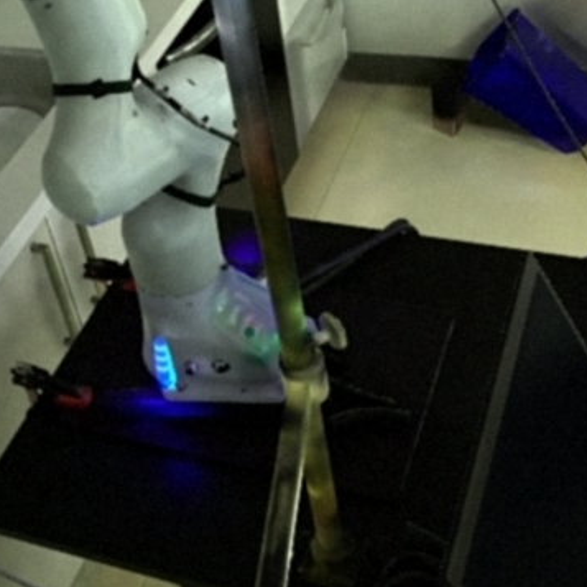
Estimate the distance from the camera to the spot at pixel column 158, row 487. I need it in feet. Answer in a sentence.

The spot at pixel column 158, row 487 sits about 4.5 ft away.

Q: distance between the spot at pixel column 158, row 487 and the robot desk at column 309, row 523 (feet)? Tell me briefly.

Around 0.6 ft.

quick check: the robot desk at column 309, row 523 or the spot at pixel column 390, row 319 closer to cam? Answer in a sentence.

It's the robot desk at column 309, row 523.

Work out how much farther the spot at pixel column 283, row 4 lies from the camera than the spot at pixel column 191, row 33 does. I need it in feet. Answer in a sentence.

The gap is 1.6 ft.

